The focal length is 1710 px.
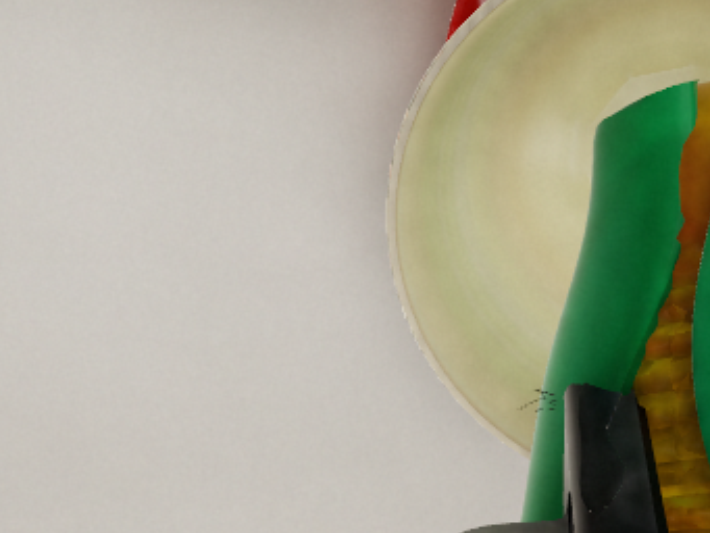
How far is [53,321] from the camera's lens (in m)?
0.277

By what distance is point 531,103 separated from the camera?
24.9 centimetres

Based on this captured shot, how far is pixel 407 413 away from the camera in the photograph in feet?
0.911

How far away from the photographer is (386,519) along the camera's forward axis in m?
0.284

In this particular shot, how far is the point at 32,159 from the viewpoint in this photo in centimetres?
26.8

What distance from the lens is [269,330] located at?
0.274 meters

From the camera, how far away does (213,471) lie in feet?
0.930
